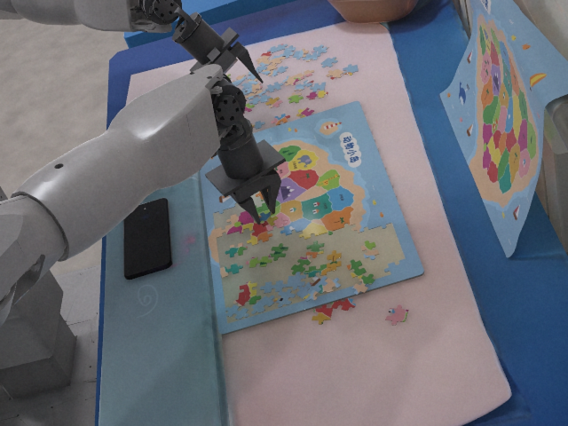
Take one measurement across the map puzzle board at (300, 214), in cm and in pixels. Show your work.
Real size ≈ 29.8 cm
Opposite edges: (208, 242), (392, 187)
Size in the image = √((392 − 208)² + (242 − 187)²) = 192 px
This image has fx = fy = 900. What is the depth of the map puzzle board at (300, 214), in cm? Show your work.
Distance = focal length × real size / size in the image = 900 × 29.8 / 192 = 139.7 cm
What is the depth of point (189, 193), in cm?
150.2
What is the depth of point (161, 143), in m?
1.085
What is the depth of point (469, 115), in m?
1.437
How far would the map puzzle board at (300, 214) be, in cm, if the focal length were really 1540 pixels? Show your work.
Distance = focal length × real size / size in the image = 1540 × 29.8 / 192 = 239.0 cm
